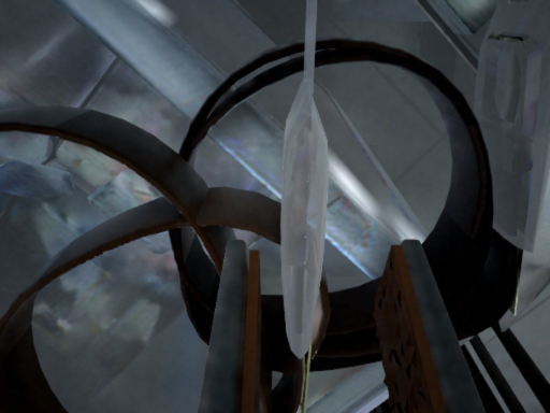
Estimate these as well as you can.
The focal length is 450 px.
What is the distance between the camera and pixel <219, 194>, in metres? Pixel <219, 194> sits about 0.178 metres away.
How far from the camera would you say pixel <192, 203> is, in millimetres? About 161 millimetres.
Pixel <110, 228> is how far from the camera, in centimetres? I'd say 17.7 centimetres.
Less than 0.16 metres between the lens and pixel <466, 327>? No
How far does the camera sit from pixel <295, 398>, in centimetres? I'd say 18.7 centimetres.
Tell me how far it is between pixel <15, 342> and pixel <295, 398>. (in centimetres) It comes to 12.5 centimetres.
